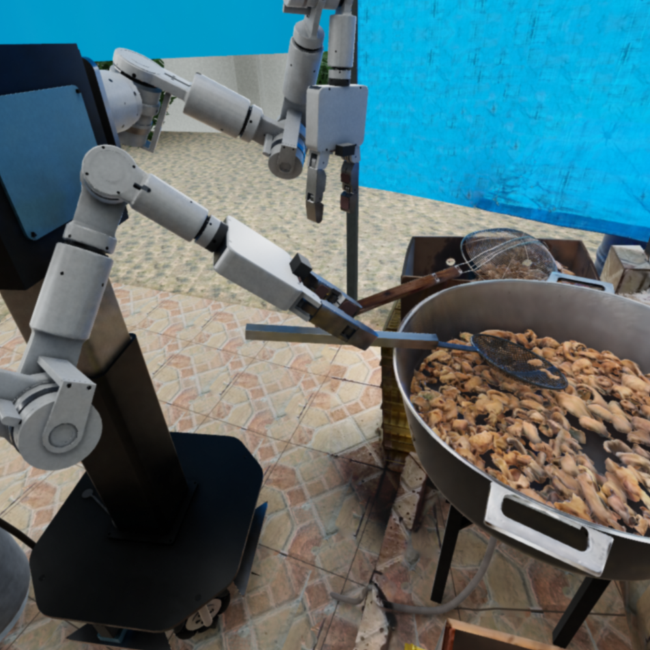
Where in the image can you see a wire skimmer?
(408,289)

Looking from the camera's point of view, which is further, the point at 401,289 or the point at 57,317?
the point at 401,289

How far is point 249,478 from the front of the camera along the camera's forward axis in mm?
1180

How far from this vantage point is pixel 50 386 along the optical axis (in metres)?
0.503

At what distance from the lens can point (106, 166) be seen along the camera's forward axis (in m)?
0.531

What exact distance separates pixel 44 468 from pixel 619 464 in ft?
2.796

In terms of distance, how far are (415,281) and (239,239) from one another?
57.3 centimetres

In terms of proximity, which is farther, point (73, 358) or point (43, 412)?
point (73, 358)

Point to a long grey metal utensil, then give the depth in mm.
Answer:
[386,339], 764 mm

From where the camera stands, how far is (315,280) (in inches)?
28.80

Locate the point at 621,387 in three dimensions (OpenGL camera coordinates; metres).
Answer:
(0.558, -0.117, -0.804)

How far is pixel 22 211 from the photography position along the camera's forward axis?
0.550 meters

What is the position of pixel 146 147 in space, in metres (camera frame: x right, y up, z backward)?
(-0.423, 0.422, -0.982)

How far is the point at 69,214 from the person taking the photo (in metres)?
0.636

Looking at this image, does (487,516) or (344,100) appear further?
(344,100)

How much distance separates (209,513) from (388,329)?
27.40 inches

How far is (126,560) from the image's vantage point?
3.299 ft

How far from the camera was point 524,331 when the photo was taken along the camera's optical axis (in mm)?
1005

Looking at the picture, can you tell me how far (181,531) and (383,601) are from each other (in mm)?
517
